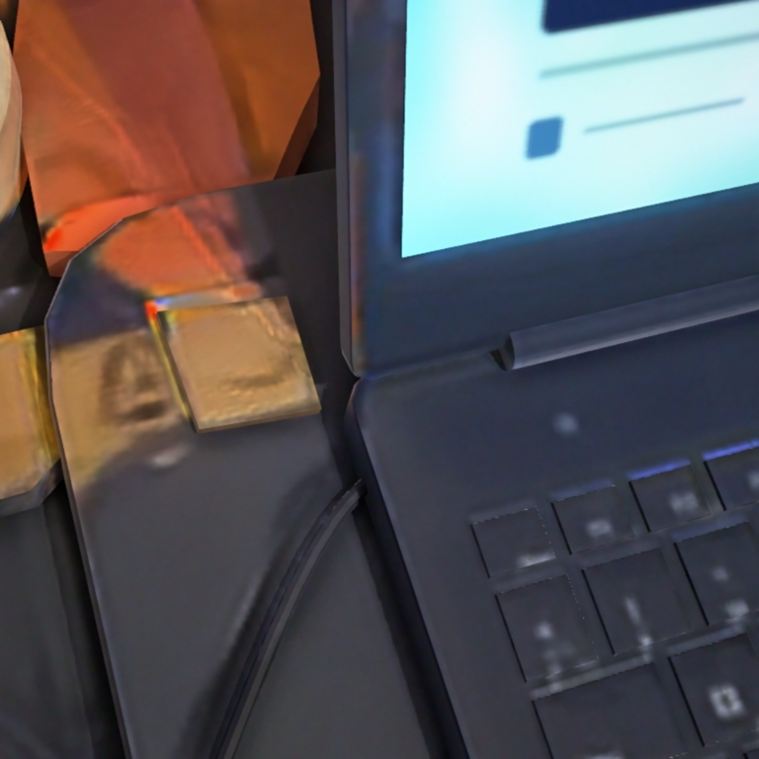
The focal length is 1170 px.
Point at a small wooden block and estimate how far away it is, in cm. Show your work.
Location: (251, 345)
Edges: (176, 372), (304, 351)
Size in pixels = sqrt((304 - 176)^2 + (372 - 351)^2) = 130 px
Real size: about 2.5 cm
Distance from the camera = focal length * real size / size in pixels = 1170 * 2.5 / 130 = 22.5 cm
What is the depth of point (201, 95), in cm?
24.8
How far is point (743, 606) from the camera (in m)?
0.207
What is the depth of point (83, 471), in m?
0.213
